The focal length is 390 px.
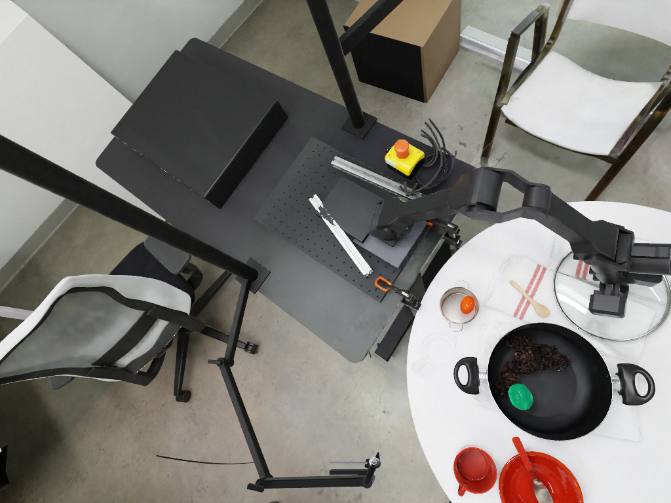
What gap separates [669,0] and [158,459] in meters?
2.71

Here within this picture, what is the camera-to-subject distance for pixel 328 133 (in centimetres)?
116.6

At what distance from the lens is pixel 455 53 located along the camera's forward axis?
2.06 meters

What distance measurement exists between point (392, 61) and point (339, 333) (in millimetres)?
1482

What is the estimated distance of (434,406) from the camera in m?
0.97

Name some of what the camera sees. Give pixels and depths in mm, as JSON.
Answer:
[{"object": "clear measuring cup", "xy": [440, 353], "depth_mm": 1002}, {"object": "white chair", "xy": [595, 106], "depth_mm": 1421}, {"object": "green toy broccoli", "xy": [519, 399], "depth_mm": 854}, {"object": "yellow emergency stop box", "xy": [407, 169], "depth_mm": 1003}, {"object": "black pot", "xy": [574, 410], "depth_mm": 879}, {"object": "desk chair", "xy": [100, 314], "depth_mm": 1228}]

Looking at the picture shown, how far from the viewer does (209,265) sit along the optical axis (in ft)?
6.89

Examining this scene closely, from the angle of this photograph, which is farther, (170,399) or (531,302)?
(170,399)

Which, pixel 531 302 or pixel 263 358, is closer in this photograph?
pixel 531 302

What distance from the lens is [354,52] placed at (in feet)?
6.54

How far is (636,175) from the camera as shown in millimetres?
1662

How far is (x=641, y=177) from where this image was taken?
165.4 cm

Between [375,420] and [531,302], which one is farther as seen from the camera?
[375,420]

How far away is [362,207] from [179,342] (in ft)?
4.29

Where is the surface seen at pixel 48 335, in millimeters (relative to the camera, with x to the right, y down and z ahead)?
(-788, 231, 1062)

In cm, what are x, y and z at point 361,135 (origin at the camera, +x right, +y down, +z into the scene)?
(7.5, -33.7, 112.4)

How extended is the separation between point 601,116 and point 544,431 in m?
1.14

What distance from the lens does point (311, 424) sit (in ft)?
5.61
